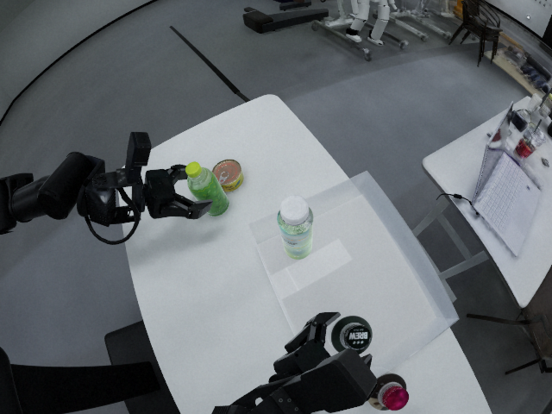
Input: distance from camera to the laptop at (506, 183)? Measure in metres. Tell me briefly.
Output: Around 0.584 meters.
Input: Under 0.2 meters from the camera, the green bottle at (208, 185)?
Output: no
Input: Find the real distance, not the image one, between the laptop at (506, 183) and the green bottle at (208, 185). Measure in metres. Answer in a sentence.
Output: I get 0.945 meters.
